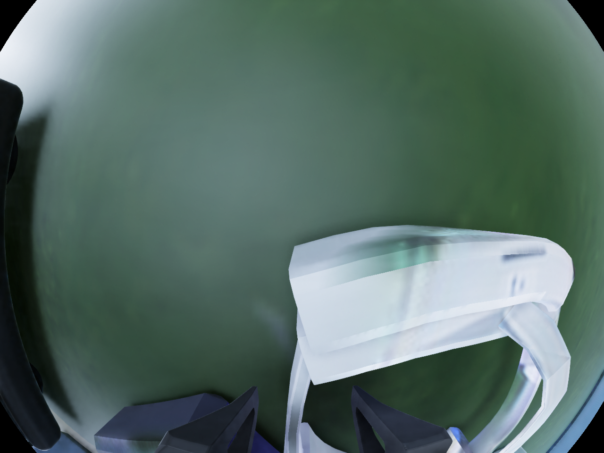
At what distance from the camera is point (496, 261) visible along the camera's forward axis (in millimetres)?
76

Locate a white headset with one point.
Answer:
(393, 295)

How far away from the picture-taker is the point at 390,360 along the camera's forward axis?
0.09 metres

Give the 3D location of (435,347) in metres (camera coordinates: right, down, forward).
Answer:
(0.059, 0.053, 0.086)

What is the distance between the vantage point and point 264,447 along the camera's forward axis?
0.474 ft

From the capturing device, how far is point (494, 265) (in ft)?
0.25

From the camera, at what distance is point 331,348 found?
7.9 cm

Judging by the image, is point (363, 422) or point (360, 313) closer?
point (360, 313)

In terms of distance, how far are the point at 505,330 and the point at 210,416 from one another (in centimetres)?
14.3

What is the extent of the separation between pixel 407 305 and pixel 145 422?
21.9 centimetres

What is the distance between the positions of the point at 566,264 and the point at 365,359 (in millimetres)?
130

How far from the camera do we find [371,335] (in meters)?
0.08

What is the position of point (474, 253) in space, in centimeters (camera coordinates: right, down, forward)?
(6.7, 1.0, 7.7)

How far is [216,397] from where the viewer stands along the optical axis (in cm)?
15.3

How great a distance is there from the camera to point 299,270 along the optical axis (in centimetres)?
8.2

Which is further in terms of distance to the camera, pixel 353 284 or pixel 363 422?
pixel 363 422

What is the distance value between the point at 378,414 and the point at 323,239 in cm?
10.0
